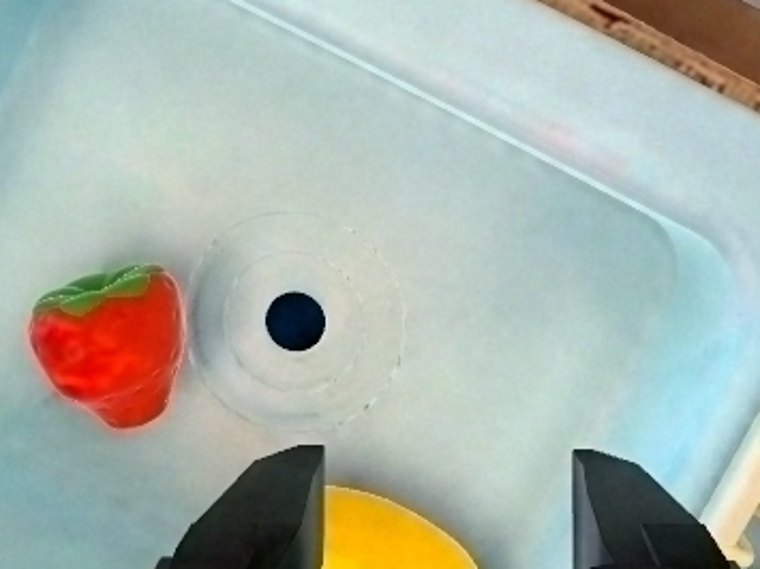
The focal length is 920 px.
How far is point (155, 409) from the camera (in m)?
0.256
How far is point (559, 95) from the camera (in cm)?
21.0
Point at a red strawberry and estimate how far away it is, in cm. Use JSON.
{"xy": [82, 326], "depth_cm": 23.4}
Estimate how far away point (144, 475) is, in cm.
28.0
